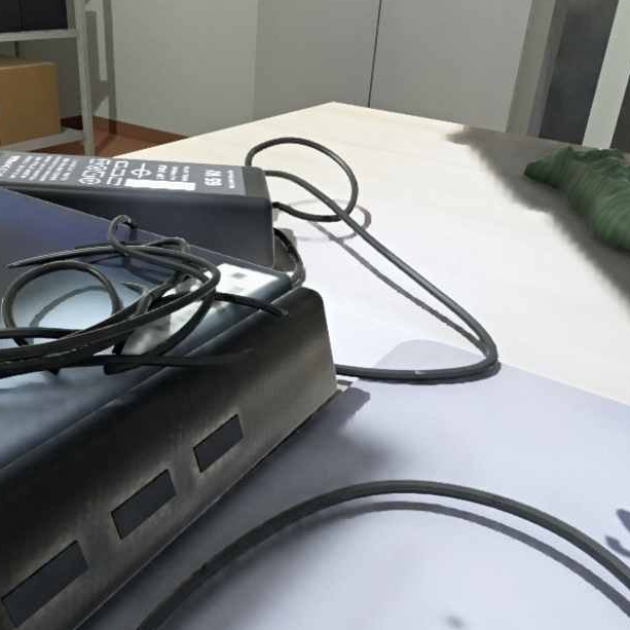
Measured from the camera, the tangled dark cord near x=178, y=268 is 14.3cm away.
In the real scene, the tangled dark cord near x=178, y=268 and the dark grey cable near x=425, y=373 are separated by 7.6cm, point to point.
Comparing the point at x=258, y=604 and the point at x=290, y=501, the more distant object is the point at x=290, y=501.
